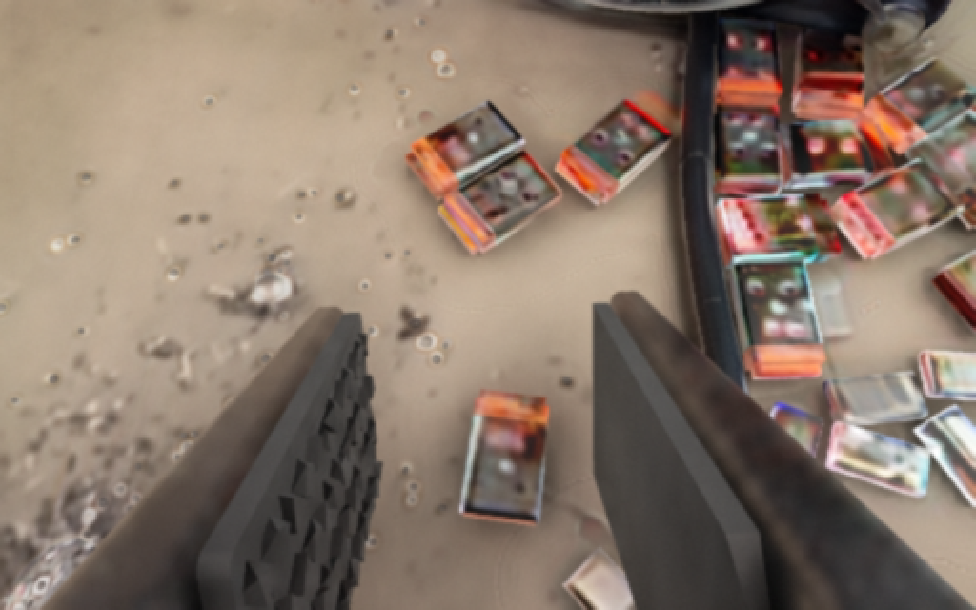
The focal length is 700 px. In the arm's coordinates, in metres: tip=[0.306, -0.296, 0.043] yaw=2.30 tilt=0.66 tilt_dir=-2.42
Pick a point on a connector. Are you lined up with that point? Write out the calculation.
Connector: at (818, 79)
Where the gripper would land, going straight down: (484, 423)
Offset right in the image ≈ 0.067 m
Offset up in the image ≈ 0.063 m
Image right, in the arm's axes = (cos(yaw), sin(yaw)) = (cos(2.30), sin(2.30)) = (-0.666, 0.746)
Image up, in the arm's axes = (-sin(yaw), cos(yaw)) = (-0.746, -0.666)
Move = offset right × image right + offset up × image up = 0.067 × (-0.666, 0.746) + 0.063 × (-0.746, -0.666) = (-0.092, 0.008) m
New position = tip + move = (0.306, -0.296) + (-0.092, 0.008) = (0.214, -0.288) m
Length of the move = √((-0.092)² + 0.008²) = 0.092 m
Lined up (within 0.02 m)? 0.092 ≥ 0.02, so no
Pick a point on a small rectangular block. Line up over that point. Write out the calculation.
Small rectangular block: at (893, 458)
Where the gripper would land, going straight down: (484, 423)
Offset right in the image ≈ 0.062 m
Offset up in the image ≈ -0.009 m
Image right, in the arm's axes = (cos(yaw), sin(yaw)) = (cos(2.30), sin(2.30)) = (-0.666, 0.746)
Image up, in the arm's axes = (-sin(yaw), cos(yaw)) = (-0.746, -0.666)
Move = offset right × image right + offset up × image up = 0.062 × (-0.666, 0.746) + (-0.009) × (-0.746, -0.666) = (-0.035, 0.052) m
New position = tip + move = (0.306, -0.296) + (-0.035, 0.052) = (0.271, -0.244) m
Length of the move = √((-0.035)² + 0.052²) = 0.063 m
Lined up before the move (within 0.02 m)? 0.063 ≥ 0.02, so no
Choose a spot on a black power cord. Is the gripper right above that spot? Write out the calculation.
Black power cord: at (704, 288)
Where the gripper would land, going straight down: (484, 423)
Offset right in the image ≈ 0.037 m
Offset up in the image ≈ 0.021 m
Image right, in the arm's axes = (cos(yaw), sin(yaw)) = (cos(2.30), sin(2.30)) = (-0.666, 0.746)
Image up, in the arm's axes = (-sin(yaw), cos(yaw)) = (-0.746, -0.666)
Move = offset right × image right + offset up × image up = 0.037 × (-0.666, 0.746) + 0.021 × (-0.746, -0.666) = (-0.040, 0.014) m
New position = tip + move = (0.306, -0.296) + (-0.040, 0.014) = (0.266, -0.282) m
Length of the move = √((-0.040)² + 0.014²) = 0.042 m
Lined up (within 0.02 m)? 0.042 ≥ 0.02, so no
